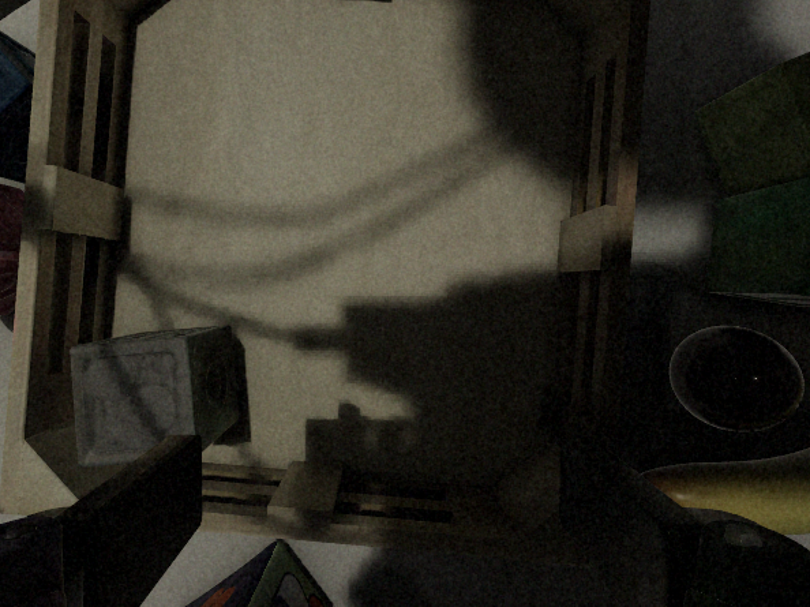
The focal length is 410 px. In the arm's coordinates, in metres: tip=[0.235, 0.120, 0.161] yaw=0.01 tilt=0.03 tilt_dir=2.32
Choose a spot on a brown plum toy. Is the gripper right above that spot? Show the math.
Brown plum toy: pixel (743, 394)
Going straight down, the gripper lands at: (385, 363)
Offset right in the picture ≈ 0.165 m
Offset up in the picture ≈ -0.007 m
Picture right, in the arm's axes = (cos(yaw), sin(yaw)) = (cos(0.01), sin(0.01)) = (1.000, 0.010)
Picture up, in the arm's axes = (-sin(yaw), cos(yaw)) = (-0.010, 1.000)
Move = offset right × picture right + offset up × picture up = 0.165 × (1.000, 0.010) + (-0.007) × (-0.010, 1.000) = (0.165, -0.005) m
Target = tip + move = (0.235, 0.120) + (0.165, -0.005) = (0.400, 0.115) m
Distance to move = √(0.165² + (-0.005)²) = 0.165 m
Lined up (within 0.02 m)? 0.165 ≥ 0.02, so no
